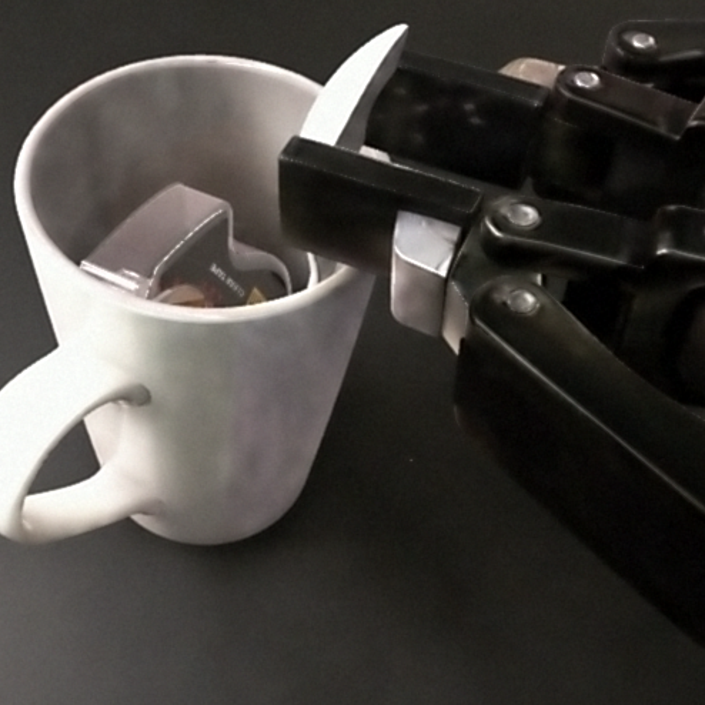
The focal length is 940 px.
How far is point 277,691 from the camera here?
274mm

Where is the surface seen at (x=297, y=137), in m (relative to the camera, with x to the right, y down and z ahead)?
(-0.010, -0.038, 0.170)

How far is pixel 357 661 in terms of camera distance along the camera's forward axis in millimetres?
283

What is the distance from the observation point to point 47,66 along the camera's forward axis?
16.55 inches

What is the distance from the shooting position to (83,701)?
26.6cm

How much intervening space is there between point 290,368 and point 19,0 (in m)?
0.316

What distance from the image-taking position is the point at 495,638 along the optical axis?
0.960 feet

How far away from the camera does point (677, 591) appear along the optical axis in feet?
0.427

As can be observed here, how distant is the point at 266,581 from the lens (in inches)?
11.57

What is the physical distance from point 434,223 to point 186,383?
0.078 metres

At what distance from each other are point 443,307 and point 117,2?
358 mm

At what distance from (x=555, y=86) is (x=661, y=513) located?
0.089 meters

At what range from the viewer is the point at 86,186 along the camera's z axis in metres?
0.243

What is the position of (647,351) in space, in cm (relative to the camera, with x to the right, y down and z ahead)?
(5.0, 0.0, 15.9)

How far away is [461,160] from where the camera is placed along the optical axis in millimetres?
195

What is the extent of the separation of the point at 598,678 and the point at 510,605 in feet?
0.112

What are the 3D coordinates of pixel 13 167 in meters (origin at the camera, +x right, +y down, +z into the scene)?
(-0.136, -0.074, 0.382)
